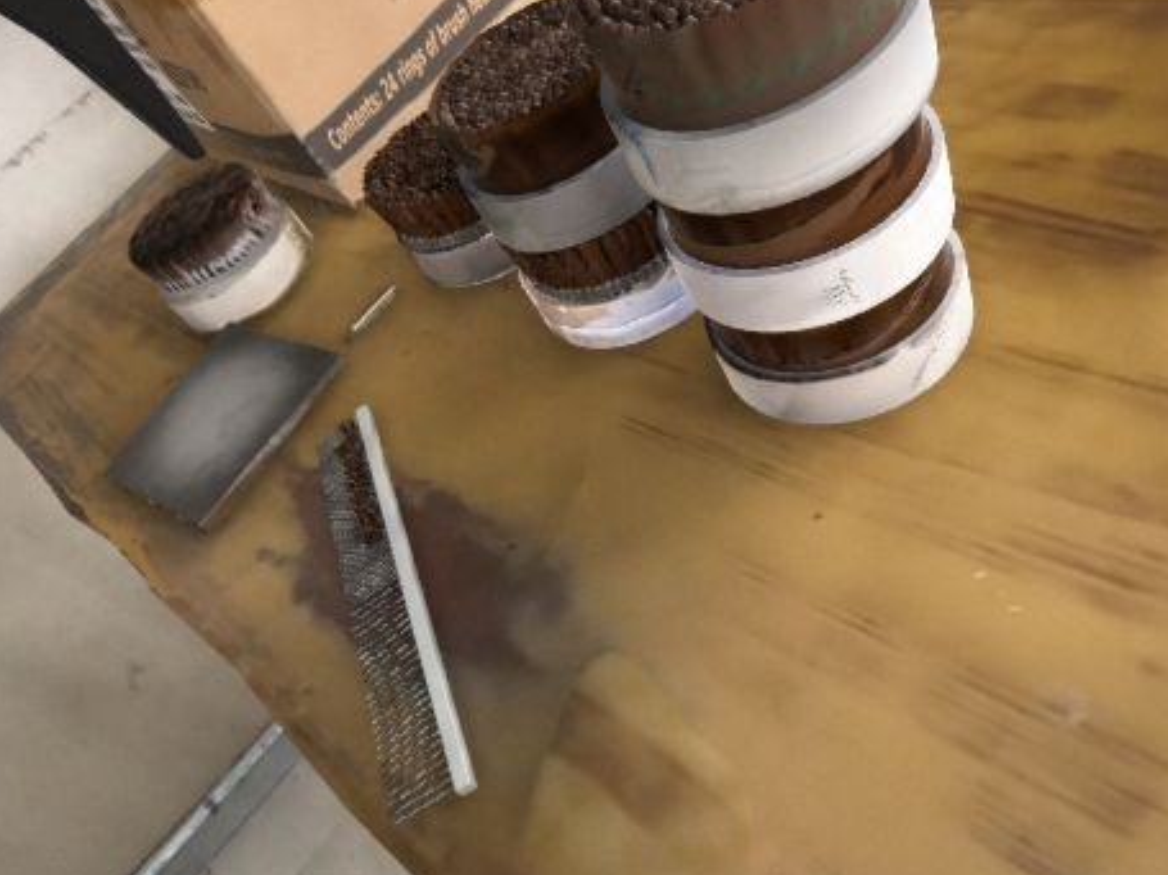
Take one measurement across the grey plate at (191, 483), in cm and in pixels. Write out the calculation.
True size ≈ 10.1 cm
Edge pixels: (154, 505), (285, 339)
Size in the image = √((285 - 154)² + (505 - 339)²) = 211 px
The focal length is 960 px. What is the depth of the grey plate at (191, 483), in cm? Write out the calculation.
Distance from the camera = focal length · true size / size in the image = 960 · 10.1 / 211 = 46.0 cm
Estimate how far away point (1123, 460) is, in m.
0.261
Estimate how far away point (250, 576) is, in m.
0.391
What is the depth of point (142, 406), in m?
0.511
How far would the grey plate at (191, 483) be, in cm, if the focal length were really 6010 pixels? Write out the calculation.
Distance from the camera = focal length · true size / size in the image = 6010 · 10.1 / 211 = 287.7 cm
